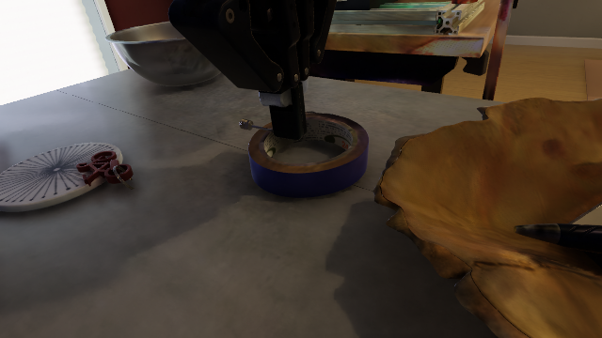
- proximity winner the surface at 413,264 vs the red bicycle shaped keychain located at 114,169: The surface at 413,264
- farther from viewpoint the dark pen located at 556,234 vs the surface at 277,309: The surface at 277,309
- farther from lens, the blue tape roll located at 297,175 or the surface at 375,285: The blue tape roll located at 297,175
- camera depth of the surface at 26,155: 339 millimeters
